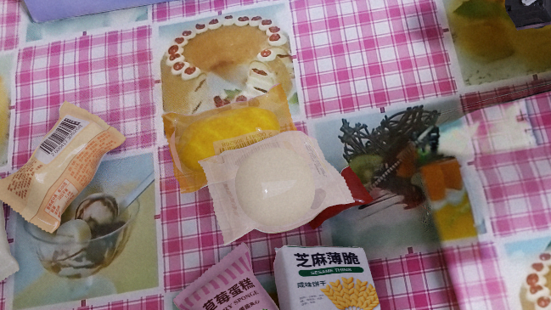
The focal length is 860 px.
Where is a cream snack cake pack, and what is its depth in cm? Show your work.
Position in the image: (29, 188)
Endpoints: (19, 213), (95, 114)
Apparent span = √((95 - 19)² + (213 - 114)²) = 125 px
Actual span ≈ 9.9 cm
Distance from the camera = focal length × actual span / apparent span = 860 × 9.9 / 125 = 68.1 cm
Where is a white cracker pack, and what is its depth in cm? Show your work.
Position in the image: (333, 280)
Endpoints: (276, 291), (374, 285)
Apparent span = √((374 - 276)² + (291 - 285)²) = 98 px
Actual span ≈ 7.0 cm
Distance from the camera = focal length × actual span / apparent span = 860 × 7.0 / 98 = 61.4 cm
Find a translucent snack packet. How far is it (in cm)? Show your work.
Position in the image: (259, 182)
Endpoints: (213, 205), (332, 165)
Apparent span = √((332 - 213)² + (205 - 165)²) = 126 px
Actual span ≈ 9.7 cm
Distance from the camera = focal length × actual span / apparent span = 860 × 9.7 / 126 = 66.2 cm
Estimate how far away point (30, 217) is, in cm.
67.9
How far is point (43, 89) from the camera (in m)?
0.762
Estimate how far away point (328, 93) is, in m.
0.718
